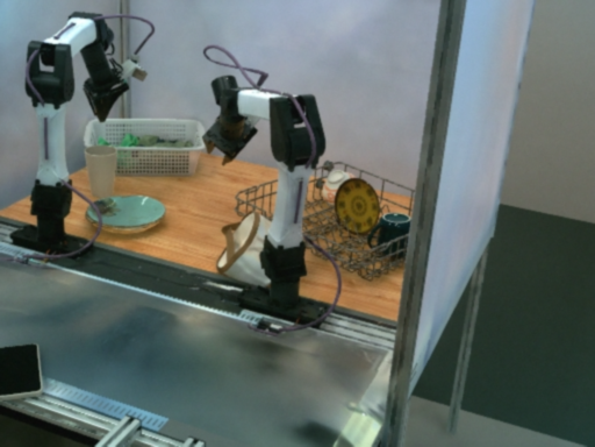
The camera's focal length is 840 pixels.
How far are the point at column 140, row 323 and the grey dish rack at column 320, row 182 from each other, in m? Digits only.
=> 0.86
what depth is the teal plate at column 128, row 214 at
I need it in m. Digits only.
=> 2.20
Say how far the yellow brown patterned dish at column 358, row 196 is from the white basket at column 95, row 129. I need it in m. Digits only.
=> 0.91
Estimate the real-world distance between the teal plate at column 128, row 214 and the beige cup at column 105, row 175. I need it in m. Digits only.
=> 0.17
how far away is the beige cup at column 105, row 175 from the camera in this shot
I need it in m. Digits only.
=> 2.29
